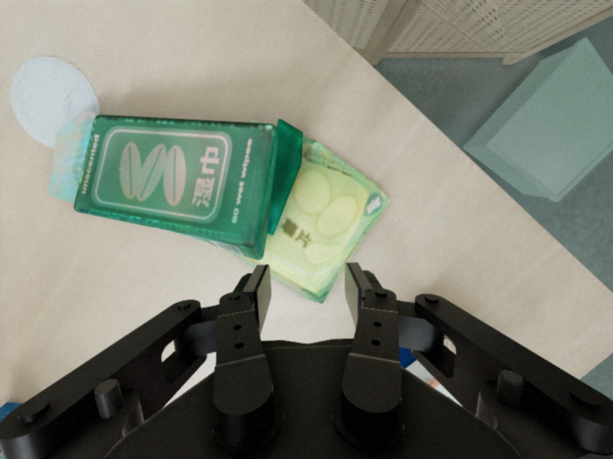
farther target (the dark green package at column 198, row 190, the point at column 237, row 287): The dark green package at column 198, row 190.
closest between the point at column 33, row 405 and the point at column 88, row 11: The point at column 33, row 405.
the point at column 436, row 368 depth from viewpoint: 96 mm.
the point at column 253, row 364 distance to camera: 62 mm.
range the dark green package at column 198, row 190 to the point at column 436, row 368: 180 mm.
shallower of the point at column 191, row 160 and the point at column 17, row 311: The point at column 191, row 160.
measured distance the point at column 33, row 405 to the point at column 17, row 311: 339 mm.
